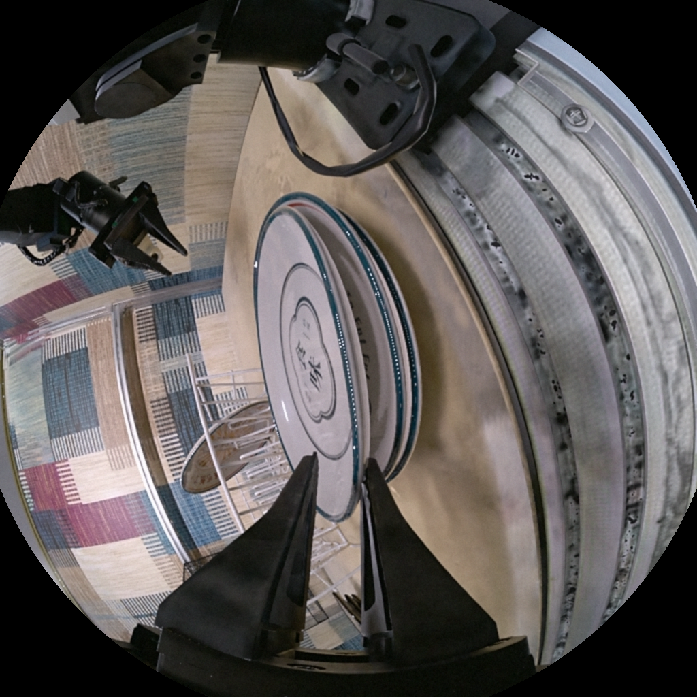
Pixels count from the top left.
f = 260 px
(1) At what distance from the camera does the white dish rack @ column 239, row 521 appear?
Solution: 178 mm
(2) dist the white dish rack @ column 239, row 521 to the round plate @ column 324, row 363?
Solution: 168 mm
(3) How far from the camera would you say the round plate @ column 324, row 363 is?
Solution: 145 mm
